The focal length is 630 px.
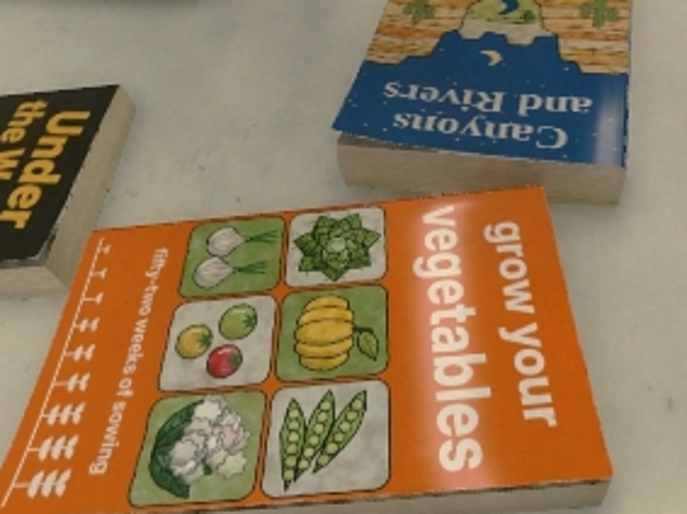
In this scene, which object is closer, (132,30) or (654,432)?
(654,432)

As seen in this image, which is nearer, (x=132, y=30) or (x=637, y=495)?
(x=637, y=495)

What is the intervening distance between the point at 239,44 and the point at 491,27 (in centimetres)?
16.1

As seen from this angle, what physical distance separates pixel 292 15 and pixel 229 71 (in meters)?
0.062

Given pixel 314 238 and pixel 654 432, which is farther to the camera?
pixel 314 238

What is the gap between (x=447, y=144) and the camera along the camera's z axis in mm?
282

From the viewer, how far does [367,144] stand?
29.4 centimetres

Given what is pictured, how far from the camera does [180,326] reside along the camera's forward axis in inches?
9.82

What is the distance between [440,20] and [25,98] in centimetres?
23.2

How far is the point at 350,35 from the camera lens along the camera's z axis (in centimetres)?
39.7

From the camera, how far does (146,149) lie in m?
0.364

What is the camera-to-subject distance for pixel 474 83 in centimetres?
30.7

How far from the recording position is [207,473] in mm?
205

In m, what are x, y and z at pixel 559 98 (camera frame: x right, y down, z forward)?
(0.101, -0.074, 0.291)

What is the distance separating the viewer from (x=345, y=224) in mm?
268

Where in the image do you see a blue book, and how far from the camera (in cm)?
[549, 73], 30.2 cm

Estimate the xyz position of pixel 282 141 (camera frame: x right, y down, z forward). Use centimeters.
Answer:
(-3.0, -6.0, 34.7)
